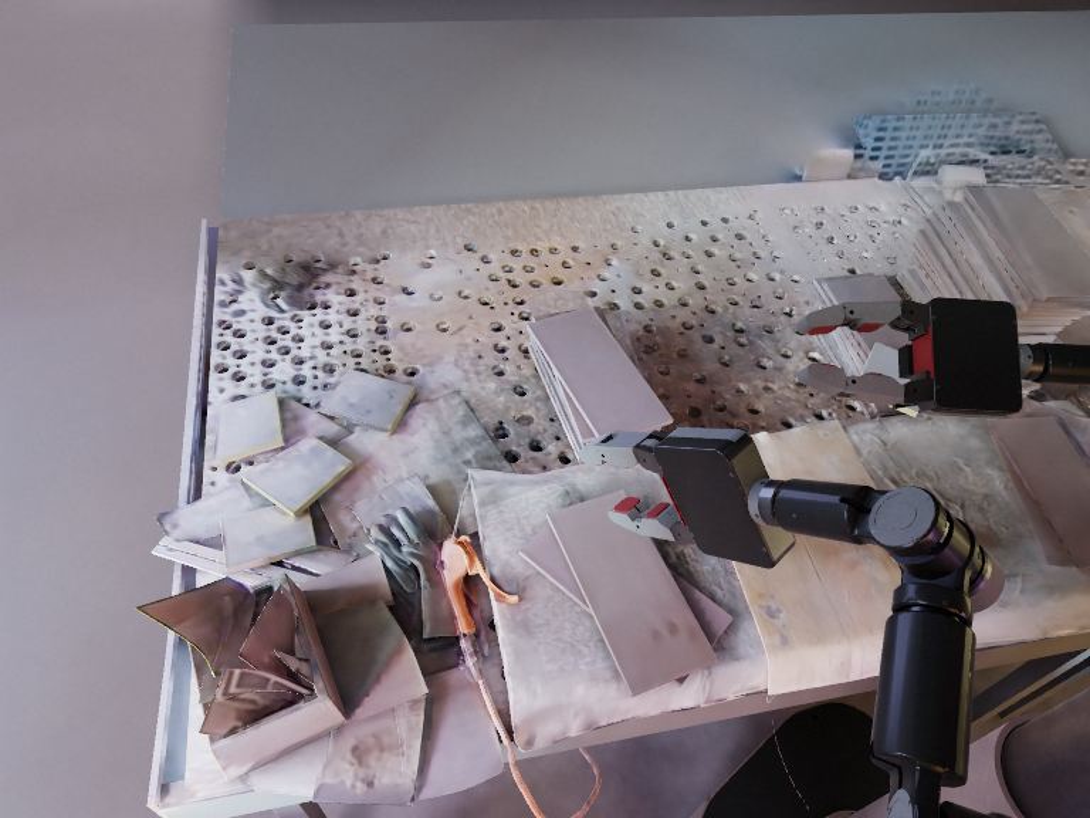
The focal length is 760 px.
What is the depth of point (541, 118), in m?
1.893
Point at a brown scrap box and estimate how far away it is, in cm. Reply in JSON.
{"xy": [290, 685], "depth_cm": 85.8}
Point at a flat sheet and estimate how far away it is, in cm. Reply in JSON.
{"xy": [383, 680], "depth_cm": 95.6}
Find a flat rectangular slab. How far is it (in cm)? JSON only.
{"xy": [582, 357], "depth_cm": 123.5}
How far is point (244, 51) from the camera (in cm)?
200.3
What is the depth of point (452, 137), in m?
1.812
